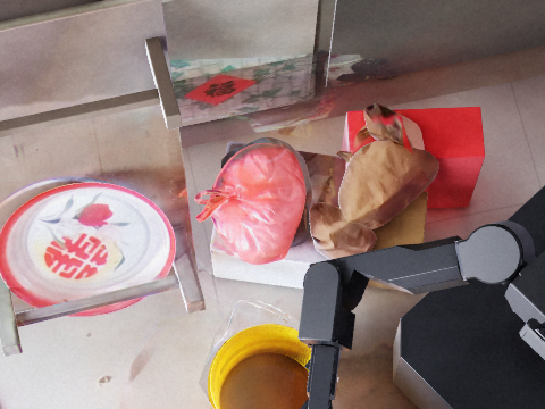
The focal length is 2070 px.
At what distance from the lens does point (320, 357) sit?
422.5 cm

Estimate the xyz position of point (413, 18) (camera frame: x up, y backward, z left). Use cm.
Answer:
(40.4, -451.4, -30.8)

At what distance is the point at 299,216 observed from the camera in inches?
179.86

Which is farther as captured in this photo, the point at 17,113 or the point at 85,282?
the point at 85,282

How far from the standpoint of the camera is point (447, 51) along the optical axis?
4731mm

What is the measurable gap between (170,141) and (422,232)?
0.63 m

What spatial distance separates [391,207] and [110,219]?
2.038ft

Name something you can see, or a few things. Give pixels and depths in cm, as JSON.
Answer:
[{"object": "brown bag", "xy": [387, 169], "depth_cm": 453.2}]

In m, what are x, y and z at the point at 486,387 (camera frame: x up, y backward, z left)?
(-0.398, -4.498, -0.464)

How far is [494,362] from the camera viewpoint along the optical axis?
14.822 ft

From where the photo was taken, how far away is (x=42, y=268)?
4608 mm

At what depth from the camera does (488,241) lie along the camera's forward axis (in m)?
4.11

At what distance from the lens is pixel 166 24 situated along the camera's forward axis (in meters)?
4.26

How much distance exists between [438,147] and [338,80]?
0.31 meters

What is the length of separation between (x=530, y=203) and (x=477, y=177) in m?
0.14

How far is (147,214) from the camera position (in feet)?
14.88

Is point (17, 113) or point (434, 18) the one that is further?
point (434, 18)

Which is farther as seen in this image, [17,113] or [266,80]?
[266,80]
